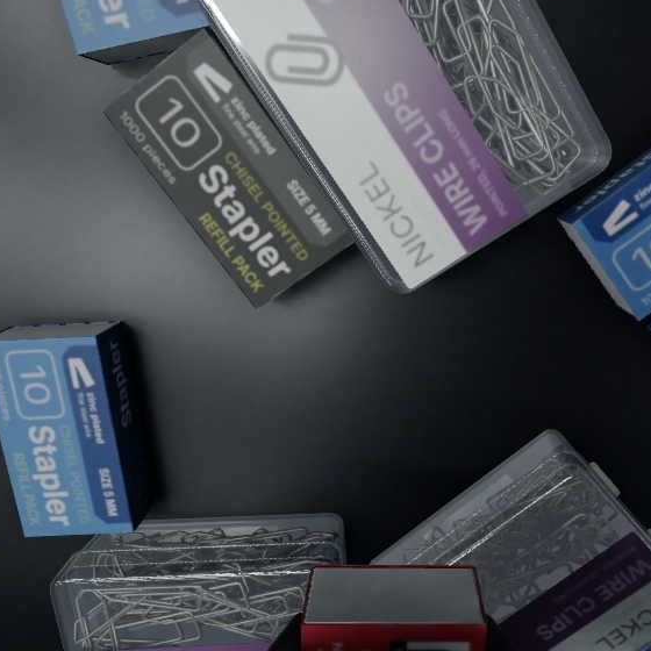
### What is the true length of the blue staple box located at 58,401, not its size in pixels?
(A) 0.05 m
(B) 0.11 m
(A)

